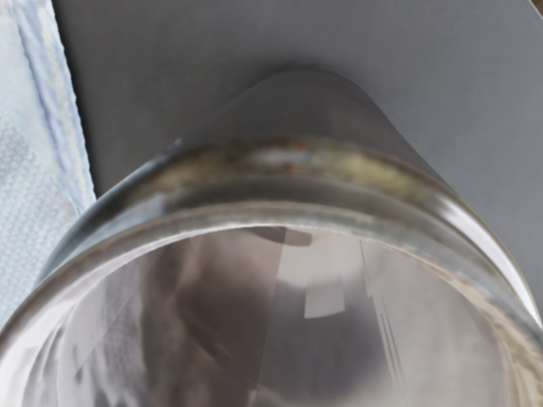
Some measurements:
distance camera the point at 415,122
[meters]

around 0.252 m

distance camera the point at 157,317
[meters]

around 0.129 m

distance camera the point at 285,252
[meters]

around 0.222 m

